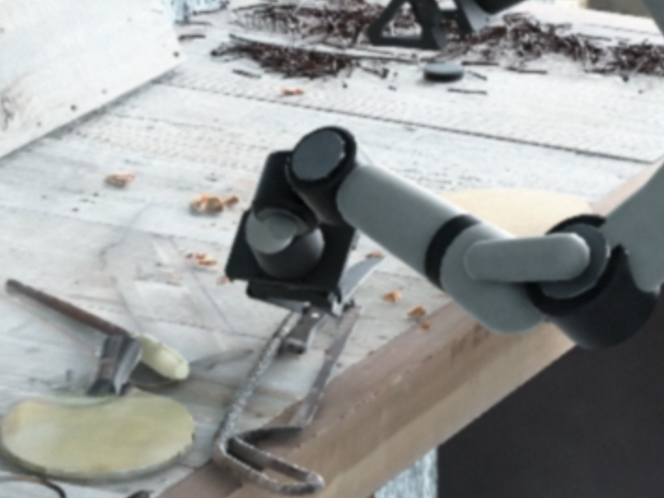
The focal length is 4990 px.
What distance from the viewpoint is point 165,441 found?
3953mm

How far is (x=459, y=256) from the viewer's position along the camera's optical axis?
3.85 meters

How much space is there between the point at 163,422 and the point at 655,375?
157.6 cm

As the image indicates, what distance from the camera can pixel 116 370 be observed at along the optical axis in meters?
4.07

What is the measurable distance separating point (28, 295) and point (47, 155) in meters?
0.41

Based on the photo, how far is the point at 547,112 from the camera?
482.6cm

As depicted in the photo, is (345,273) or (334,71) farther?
(334,71)

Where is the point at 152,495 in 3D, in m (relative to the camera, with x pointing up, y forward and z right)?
(-0.191, 3.868, -0.139)

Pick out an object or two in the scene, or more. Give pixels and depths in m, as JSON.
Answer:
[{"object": "file", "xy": [168, 364], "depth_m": 4.098}, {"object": "table tennis paddle", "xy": [83, 437], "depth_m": 3.958}]

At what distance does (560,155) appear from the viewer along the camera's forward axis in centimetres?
470.1

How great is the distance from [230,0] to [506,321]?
140.7 cm

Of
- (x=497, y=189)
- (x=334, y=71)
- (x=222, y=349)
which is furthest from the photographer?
(x=334, y=71)

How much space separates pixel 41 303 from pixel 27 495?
0.50 metres

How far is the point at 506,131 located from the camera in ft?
15.64

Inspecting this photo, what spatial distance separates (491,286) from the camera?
3.82 m

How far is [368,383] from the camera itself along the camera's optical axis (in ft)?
13.48

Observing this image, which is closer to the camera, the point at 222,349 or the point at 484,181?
the point at 222,349

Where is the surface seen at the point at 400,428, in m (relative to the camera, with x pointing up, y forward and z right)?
(-0.149, 4.139, 0.056)
